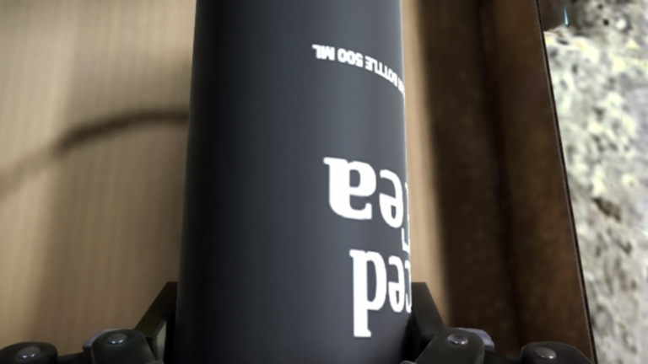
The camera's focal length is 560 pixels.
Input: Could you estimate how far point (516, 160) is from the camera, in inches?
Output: 8.1 inches
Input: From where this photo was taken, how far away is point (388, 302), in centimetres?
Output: 14.3 centimetres
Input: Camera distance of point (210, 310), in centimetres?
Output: 13.8 centimetres
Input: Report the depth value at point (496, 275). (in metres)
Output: 0.207 metres
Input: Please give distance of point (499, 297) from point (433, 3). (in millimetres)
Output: 125 millimetres
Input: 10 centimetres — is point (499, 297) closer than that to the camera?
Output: No
